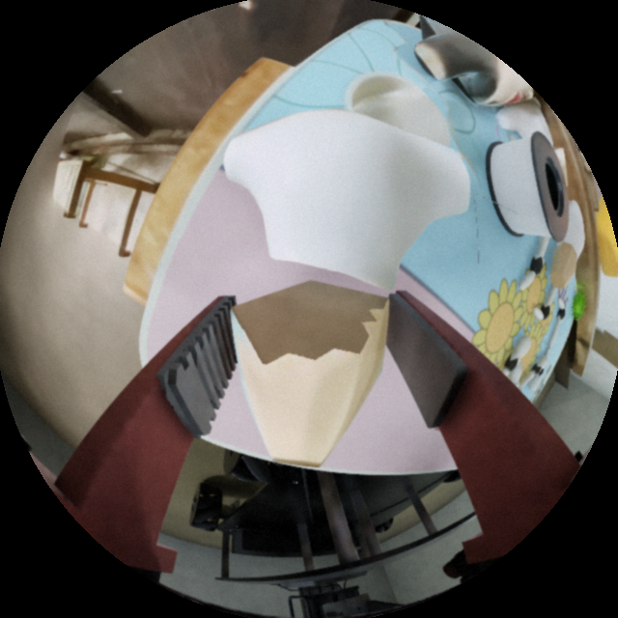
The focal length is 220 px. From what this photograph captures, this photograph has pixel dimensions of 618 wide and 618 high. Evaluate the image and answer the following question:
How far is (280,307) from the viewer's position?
61 millimetres

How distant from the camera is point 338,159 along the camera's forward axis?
4.5 centimetres

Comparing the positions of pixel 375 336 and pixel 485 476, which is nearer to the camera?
pixel 485 476

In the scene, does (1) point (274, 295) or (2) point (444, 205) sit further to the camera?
(1) point (274, 295)

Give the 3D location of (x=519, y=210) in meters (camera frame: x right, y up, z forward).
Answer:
(0.149, 0.070, 0.090)

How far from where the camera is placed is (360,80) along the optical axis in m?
0.073

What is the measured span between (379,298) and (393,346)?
16 mm

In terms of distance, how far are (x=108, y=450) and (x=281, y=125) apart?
3.41 inches

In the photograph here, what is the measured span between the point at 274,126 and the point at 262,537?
73.1cm

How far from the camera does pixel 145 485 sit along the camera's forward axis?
0.77 inches

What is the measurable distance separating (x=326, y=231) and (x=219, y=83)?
0.481 m

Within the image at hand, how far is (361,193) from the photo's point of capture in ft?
0.151

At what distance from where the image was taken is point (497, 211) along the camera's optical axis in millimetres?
108

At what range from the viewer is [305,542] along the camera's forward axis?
30.2cm

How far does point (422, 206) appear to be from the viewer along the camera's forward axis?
0.045m

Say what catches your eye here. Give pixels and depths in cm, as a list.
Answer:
- spool (514, 178): 7.9 cm

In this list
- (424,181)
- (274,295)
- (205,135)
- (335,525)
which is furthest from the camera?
(335,525)

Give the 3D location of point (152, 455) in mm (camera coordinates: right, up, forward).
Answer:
(-27, -25, 24)
